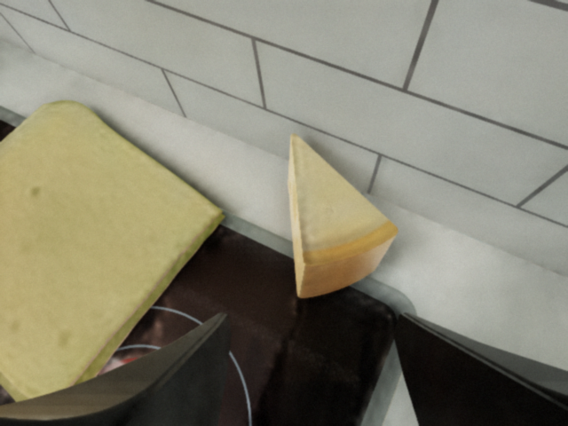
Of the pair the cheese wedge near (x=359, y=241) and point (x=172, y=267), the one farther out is point (x=172, y=267).
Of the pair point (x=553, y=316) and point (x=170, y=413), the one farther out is point (x=553, y=316).
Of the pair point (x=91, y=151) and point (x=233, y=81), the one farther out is point (x=91, y=151).
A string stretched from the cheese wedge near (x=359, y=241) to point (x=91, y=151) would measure 130 mm.
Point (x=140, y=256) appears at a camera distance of 166 mm.
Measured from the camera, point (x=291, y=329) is 160 mm away.
